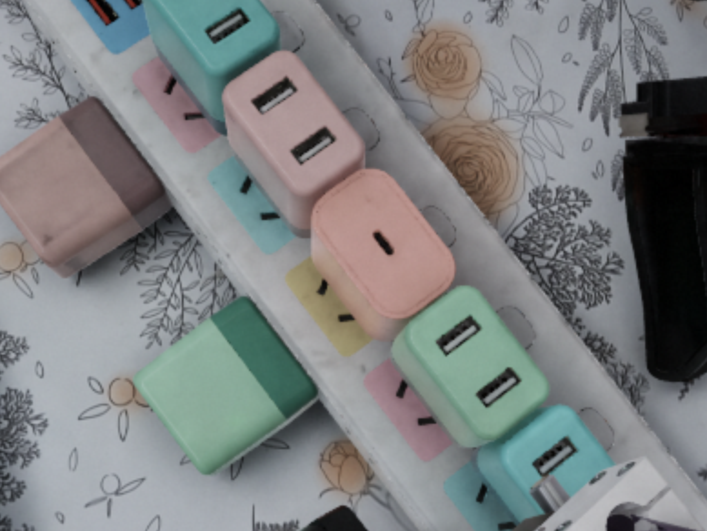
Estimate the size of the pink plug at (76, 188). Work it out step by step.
Physical size ≈ 4.5 cm
Edges: (34, 131), (119, 245)
Size in the image = √((119 − 34)² + (245 − 131)²) = 142 px
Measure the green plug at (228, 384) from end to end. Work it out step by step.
Physical size ≈ 4.5 cm
Edges: (168, 430), (284, 343)
Size in the image = √((284 − 168)² + (430 − 343)²) = 145 px
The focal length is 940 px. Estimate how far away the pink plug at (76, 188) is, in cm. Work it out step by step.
Depth = focal length × physical size ÷ size in the image = 940 × 4.5 ÷ 142 = 29.8 cm
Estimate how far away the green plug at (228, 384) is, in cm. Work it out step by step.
Depth = focal length × physical size ÷ size in the image = 940 × 4.5 ÷ 145 = 29.2 cm
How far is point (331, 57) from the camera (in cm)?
31.6
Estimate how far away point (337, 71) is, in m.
0.32
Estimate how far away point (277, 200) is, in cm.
28.6
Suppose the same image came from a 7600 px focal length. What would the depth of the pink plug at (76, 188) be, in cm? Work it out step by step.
Depth = focal length × physical size ÷ size in the image = 7600 × 4.5 ÷ 142 = 240.8 cm
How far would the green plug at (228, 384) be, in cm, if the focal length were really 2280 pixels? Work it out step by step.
Depth = focal length × physical size ÷ size in the image = 2280 × 4.5 ÷ 145 = 70.8 cm
